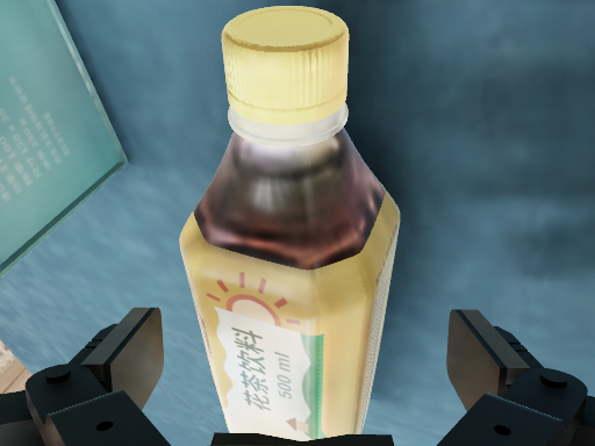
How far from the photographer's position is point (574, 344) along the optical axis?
0.181 metres

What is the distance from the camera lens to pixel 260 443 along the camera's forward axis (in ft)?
0.270

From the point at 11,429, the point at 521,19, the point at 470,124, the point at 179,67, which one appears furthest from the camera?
the point at 179,67

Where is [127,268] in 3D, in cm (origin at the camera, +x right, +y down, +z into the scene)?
(-9.3, 2.5, 26.5)

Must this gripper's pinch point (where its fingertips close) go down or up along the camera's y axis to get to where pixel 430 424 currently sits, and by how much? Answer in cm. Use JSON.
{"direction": "down", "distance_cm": 7.3}

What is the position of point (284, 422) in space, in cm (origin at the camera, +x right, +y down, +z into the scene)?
(-0.5, 7.1, 17.2)

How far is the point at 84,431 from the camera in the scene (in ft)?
0.244

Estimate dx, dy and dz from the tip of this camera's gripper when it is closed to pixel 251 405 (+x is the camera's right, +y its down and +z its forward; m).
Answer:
(-0.019, 0.032, 0.023)

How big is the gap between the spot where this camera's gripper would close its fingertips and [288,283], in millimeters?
31

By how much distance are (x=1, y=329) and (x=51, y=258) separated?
16.6 centimetres

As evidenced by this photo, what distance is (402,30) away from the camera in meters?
0.131

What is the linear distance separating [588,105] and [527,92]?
0.60 inches

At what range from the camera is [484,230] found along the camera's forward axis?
0.163 meters

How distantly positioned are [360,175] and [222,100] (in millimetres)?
63

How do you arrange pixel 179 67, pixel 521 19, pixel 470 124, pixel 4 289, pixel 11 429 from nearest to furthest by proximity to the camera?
1. pixel 11 429
2. pixel 521 19
3. pixel 470 124
4. pixel 179 67
5. pixel 4 289

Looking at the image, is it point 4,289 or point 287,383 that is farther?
point 4,289

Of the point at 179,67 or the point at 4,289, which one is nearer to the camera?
the point at 179,67

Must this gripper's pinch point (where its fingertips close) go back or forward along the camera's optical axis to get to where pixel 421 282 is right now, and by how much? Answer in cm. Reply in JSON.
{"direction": "forward", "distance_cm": 3.9}

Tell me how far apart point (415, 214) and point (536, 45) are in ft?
0.216

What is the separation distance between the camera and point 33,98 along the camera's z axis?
0.164 m

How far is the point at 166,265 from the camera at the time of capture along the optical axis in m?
0.249

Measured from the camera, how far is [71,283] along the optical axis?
302mm

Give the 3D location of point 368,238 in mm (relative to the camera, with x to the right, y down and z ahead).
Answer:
(19, 4, 131)

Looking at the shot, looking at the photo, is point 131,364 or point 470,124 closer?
point 131,364

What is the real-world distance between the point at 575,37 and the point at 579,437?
9.0cm

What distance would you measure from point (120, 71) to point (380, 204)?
10.8cm

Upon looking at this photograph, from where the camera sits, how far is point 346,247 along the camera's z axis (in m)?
0.125
